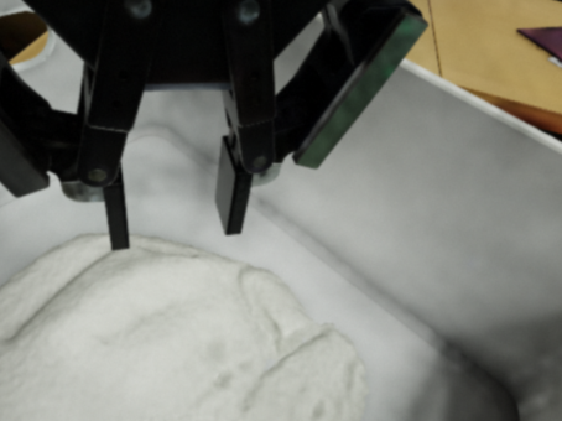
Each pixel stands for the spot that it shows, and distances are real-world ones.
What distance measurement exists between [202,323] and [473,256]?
0.166m

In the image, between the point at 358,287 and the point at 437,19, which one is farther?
the point at 437,19

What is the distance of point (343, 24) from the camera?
124 mm

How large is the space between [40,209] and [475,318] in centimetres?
30.7

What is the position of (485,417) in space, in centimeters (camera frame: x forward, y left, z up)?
(28.1, -12.7, -12.8)

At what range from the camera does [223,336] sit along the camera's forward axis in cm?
26.9

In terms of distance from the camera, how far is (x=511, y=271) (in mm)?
255

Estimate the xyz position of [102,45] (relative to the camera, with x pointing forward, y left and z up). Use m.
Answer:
(0.099, 0.042, 0.038)

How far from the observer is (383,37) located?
0.125m

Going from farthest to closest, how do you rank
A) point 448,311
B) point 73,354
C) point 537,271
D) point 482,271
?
point 448,311
point 482,271
point 537,271
point 73,354

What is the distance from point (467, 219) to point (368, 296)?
97mm

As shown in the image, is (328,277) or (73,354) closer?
(73,354)

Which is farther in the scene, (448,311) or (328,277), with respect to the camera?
(328,277)

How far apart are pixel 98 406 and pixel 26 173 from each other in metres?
0.142

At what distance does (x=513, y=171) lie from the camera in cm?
22.7

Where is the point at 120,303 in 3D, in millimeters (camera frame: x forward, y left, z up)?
(246, 90, -52)

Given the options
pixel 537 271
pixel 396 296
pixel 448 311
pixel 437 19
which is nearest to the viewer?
pixel 537 271

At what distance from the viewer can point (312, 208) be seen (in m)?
0.332

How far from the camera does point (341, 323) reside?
302 mm

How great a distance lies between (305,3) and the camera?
0.372 ft

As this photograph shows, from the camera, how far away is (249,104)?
0.125 meters

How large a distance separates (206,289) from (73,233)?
0.348 ft

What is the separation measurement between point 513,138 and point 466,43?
52.1 centimetres
